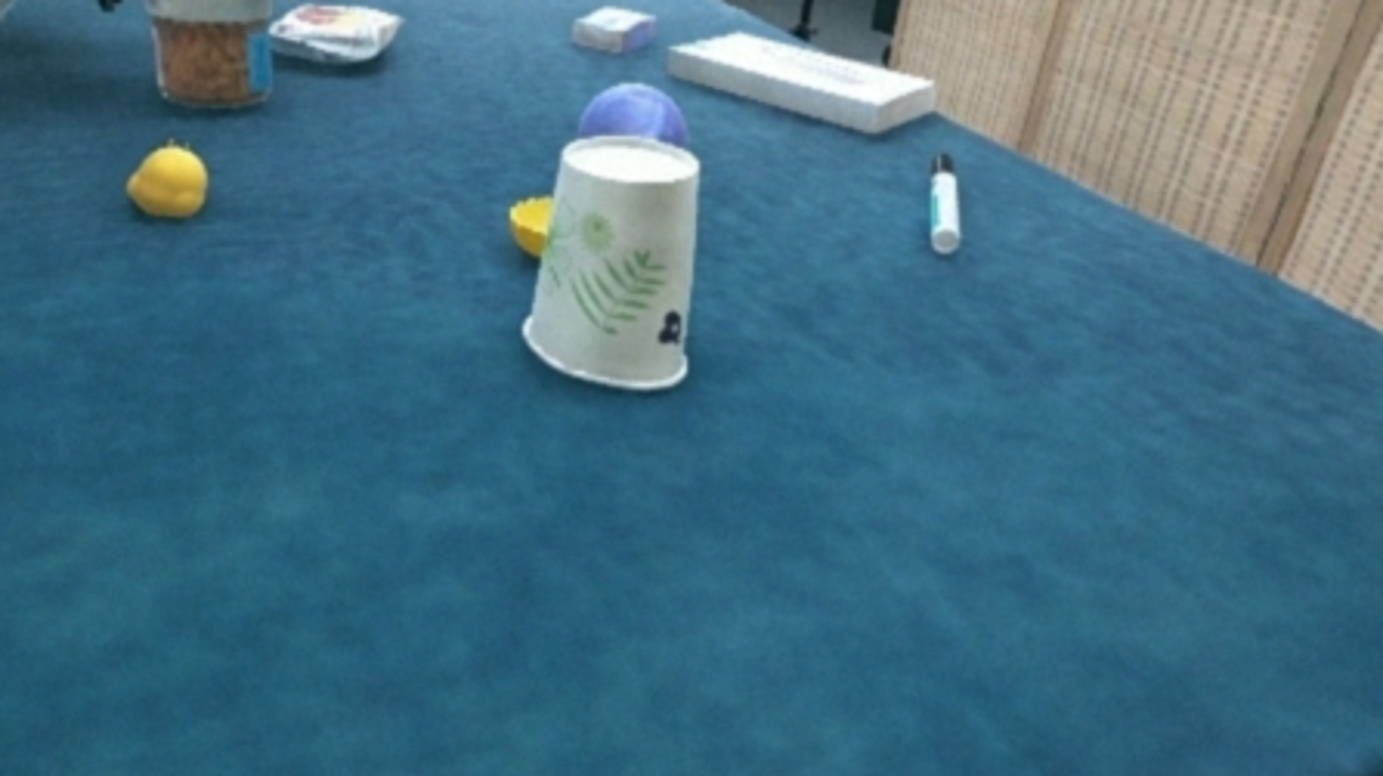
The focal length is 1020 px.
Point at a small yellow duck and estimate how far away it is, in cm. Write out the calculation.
Location: (162, 196)
Edge pixels: (145, 210), (197, 157)
Size in the image = sqrt((197 - 145)^2 + (210 - 157)^2) = 74 px
Real size: about 3.4 cm
Depth = focal length * real size / size in the image = 1020 * 3.4 / 74 = 46.9 cm
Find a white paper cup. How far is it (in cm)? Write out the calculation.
Location: (614, 301)
Edge pixels: (602, 383), (620, 136)
Size in the image = sqrt((620 - 602)^2 + (383 - 136)^2) = 248 px
Real size: about 10.1 cm
Depth = focal length * real size / size in the image = 1020 * 10.1 / 248 = 41.5 cm
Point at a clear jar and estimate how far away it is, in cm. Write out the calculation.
Location: (215, 54)
Edge pixels: (211, 22), (211, 108)
Size in the image = 108 - 22 = 86 px
Real size: about 5.3 cm
Depth = focal length * real size / size in the image = 1020 * 5.3 / 86 = 62.9 cm
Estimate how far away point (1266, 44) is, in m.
1.105
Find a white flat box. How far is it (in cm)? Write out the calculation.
Location: (864, 109)
Edge pixels: (670, 49), (927, 113)
Size in the image = sqrt((927 - 670)^2 + (113 - 49)^2) = 265 px
Real size: about 21.2 cm
Depth = focal length * real size / size in the image = 1020 * 21.2 / 265 = 81.6 cm
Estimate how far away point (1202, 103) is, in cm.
119.2
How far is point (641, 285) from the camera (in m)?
0.386
